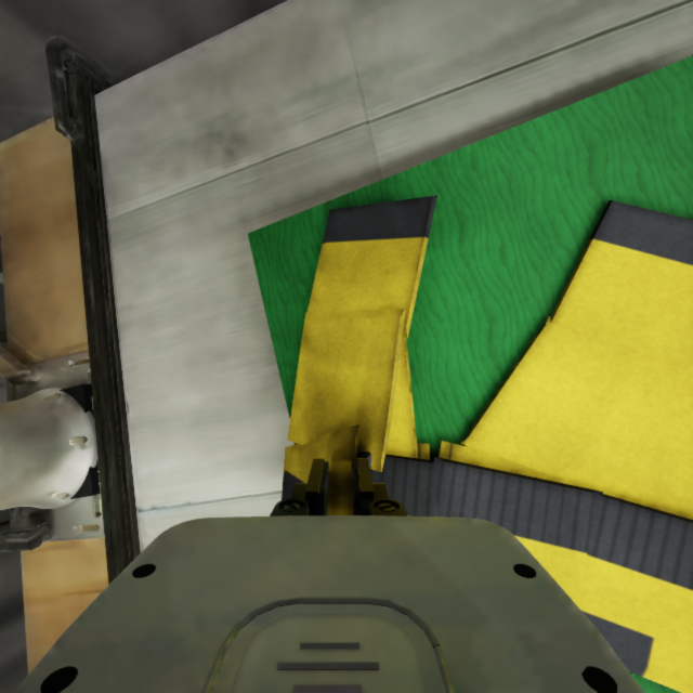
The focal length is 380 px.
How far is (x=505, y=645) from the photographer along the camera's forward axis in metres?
0.063

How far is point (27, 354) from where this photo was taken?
423 mm

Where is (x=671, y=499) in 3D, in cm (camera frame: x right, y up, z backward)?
(16.5, -7.8, -19.1)

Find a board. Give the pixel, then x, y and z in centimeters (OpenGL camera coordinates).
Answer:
(521,269), at (10.4, 4.6, -22.5)

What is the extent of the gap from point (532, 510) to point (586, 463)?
38 millimetres

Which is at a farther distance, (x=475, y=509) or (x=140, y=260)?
(x=140, y=260)

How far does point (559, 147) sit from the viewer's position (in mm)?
225

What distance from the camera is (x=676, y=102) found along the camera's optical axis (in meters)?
0.212

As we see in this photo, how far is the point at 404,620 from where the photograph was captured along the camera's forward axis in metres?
0.068

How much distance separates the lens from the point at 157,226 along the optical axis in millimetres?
390

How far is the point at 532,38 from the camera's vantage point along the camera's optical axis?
308mm

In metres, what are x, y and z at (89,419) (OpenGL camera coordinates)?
(-0.256, -0.073, -0.376)

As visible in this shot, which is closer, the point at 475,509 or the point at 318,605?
the point at 318,605

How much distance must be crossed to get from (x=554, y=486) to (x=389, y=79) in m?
0.350

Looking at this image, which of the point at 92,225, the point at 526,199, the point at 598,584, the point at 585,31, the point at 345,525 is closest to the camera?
the point at 345,525

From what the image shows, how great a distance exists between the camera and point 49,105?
489 mm

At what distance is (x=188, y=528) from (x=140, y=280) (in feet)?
1.170

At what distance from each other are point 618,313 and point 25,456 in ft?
1.486
